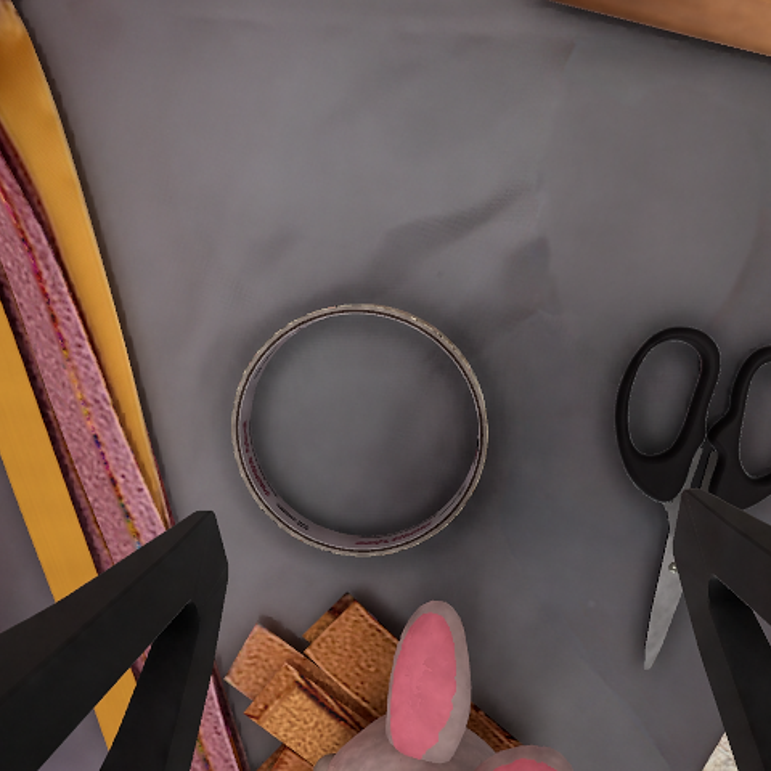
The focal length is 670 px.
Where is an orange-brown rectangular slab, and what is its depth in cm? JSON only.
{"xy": [296, 709], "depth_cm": 22.6}
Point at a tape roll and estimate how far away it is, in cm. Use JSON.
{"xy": [241, 428], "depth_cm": 21.2}
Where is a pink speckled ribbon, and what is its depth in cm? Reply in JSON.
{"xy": [66, 355], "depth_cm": 21.2}
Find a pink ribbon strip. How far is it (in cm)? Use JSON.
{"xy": [44, 405], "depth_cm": 21.8}
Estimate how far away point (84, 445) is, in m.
0.22
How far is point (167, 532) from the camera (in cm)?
9.9
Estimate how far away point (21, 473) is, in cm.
21.7
